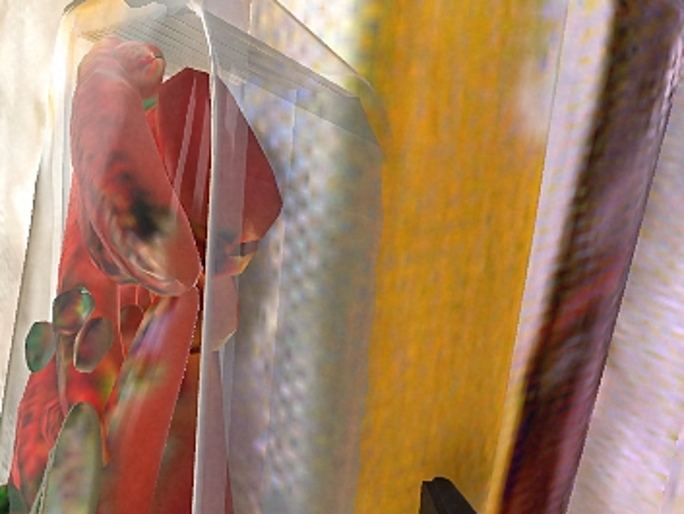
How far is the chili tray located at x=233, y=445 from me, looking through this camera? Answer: It's about 7.0 centimeters away.
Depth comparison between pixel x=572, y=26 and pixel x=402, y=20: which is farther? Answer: Farther: pixel x=572, y=26
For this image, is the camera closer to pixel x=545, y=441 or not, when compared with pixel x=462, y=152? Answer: no
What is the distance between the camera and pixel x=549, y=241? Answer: Approximately 14.4 centimeters.
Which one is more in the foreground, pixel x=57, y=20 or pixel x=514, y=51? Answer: Pixel x=514, y=51 is closer.
